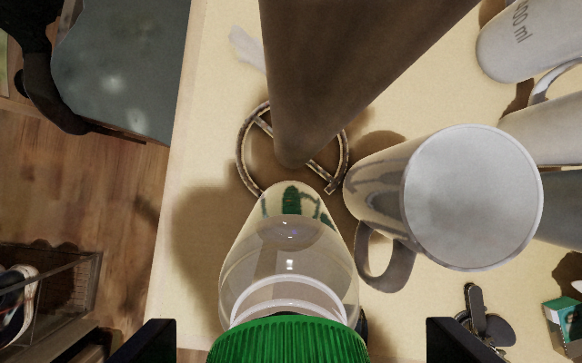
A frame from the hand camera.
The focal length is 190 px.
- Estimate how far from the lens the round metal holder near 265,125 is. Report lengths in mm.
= 216
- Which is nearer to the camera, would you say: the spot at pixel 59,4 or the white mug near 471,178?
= white mug near 471,178
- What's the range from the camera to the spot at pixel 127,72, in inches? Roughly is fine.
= 20
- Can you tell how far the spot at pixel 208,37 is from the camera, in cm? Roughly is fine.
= 23
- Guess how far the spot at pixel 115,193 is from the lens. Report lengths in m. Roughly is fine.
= 0.97
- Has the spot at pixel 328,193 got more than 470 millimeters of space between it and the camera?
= no
